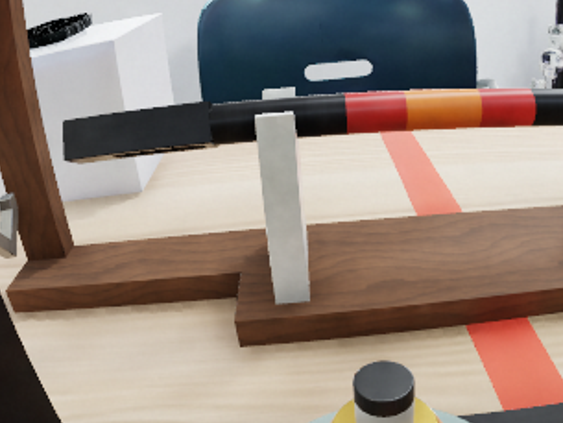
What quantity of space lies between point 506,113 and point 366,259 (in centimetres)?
6.4

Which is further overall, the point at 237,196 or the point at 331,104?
the point at 237,196

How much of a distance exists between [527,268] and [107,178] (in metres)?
0.204

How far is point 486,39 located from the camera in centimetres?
148.1

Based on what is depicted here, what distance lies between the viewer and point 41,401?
8.9 cm

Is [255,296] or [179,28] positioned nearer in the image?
[255,296]

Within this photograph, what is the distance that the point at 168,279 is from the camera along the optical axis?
17.6 centimetres

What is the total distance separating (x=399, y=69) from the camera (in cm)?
84.6

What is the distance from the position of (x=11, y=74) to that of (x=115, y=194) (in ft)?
0.369

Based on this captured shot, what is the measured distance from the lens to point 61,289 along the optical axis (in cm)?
17.9

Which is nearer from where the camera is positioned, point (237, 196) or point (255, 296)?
point (255, 296)

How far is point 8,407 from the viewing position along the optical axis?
0.079 metres

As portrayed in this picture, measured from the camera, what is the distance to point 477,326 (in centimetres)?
15.0

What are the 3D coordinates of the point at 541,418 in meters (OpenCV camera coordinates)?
(0.056, 0.046, 0.102)

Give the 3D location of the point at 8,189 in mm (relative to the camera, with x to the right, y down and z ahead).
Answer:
(-103, -9, 185)

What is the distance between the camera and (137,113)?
0.151 meters

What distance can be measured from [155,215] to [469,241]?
14.3 cm

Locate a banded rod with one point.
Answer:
[331, 111]

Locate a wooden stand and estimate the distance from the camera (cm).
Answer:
[379, 257], 17.3 cm
